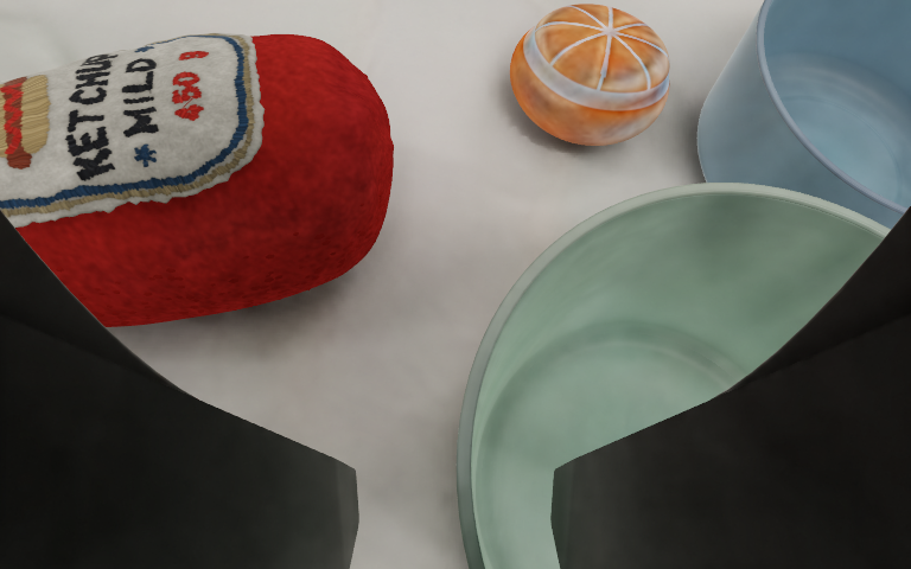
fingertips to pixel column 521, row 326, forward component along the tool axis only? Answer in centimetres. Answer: Pixel column 521, row 326 is 5.0 centimetres ahead.
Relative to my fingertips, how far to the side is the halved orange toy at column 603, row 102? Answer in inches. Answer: Roughly 2.0 inches to the right.
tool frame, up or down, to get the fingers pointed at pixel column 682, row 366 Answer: You'd move down.
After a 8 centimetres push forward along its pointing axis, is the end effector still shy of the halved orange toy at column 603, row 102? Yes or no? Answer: Yes.
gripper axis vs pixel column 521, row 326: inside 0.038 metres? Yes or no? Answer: Yes.
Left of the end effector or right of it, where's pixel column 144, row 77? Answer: It's left for pixel column 144, row 77.
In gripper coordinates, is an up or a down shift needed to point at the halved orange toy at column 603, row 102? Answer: Move the gripper up.
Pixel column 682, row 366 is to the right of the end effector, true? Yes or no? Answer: Yes.
